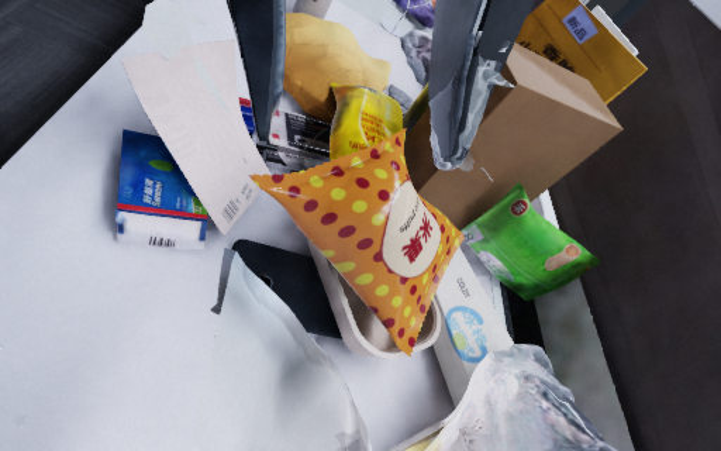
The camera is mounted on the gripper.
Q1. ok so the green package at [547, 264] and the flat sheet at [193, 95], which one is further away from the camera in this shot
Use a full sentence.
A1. From the camera's viewpoint, the farther of the green package at [547, 264] and the flat sheet at [193, 95] is the green package.

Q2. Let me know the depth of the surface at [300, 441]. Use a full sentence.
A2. The estimated depth of the surface at [300, 441] from the camera is 0.087 meters.

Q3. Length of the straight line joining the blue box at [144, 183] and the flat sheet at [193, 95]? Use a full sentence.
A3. Going straight from the blue box at [144, 183] to the flat sheet at [193, 95] covers 0.099 meters.

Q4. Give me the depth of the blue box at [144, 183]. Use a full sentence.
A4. Relative to the camera, the blue box at [144, 183] sits at a depth of 0.384 meters.

